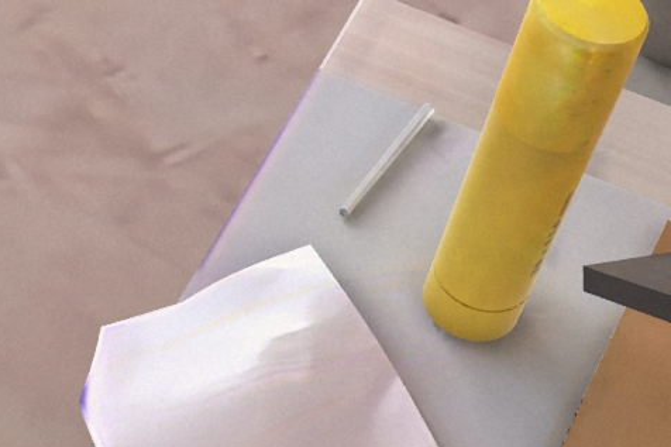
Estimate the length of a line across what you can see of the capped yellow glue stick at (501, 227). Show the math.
Actual size: about 2.8 cm
Endpoints: (452, 208), (549, 246)
Size in pixels = sqrt((549 - 452)^2 + (246 - 208)^2) = 104 px
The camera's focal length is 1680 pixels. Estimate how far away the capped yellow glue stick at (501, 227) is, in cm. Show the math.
Distance = focal length * actual size / size in pixels = 1680 * 2.8 / 104 = 45.2 cm
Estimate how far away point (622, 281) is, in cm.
35.7
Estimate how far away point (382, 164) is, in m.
0.52
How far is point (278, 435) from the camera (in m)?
0.44
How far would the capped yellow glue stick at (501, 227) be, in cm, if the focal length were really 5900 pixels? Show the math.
Distance = focal length * actual size / size in pixels = 5900 * 2.8 / 104 = 158.8 cm
